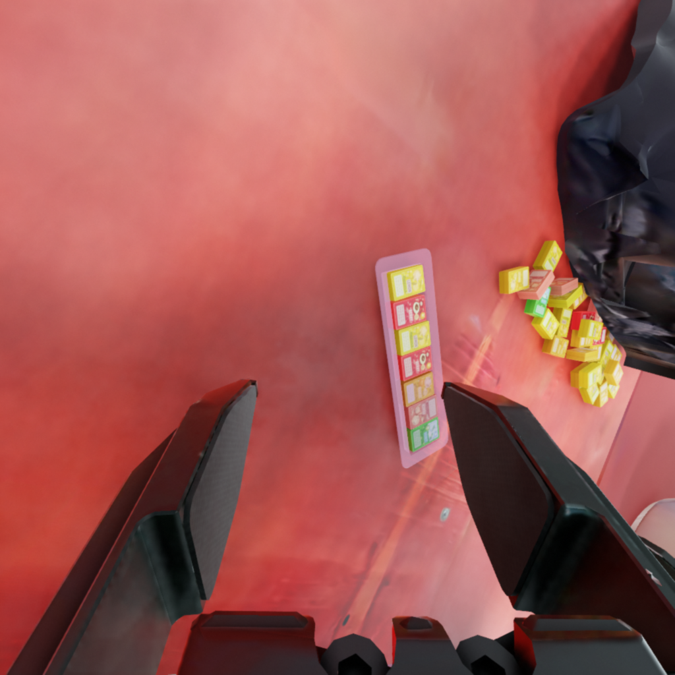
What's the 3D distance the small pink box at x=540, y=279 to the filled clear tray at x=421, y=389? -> 135mm
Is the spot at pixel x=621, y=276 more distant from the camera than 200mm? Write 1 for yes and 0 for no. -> 1
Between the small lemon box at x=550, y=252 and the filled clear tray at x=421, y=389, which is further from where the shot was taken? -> the small lemon box
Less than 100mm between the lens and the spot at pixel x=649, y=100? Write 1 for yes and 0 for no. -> 0
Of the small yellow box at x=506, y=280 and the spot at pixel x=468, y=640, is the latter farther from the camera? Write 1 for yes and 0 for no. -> 0
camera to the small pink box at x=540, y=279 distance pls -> 275mm
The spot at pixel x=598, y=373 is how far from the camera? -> 341mm
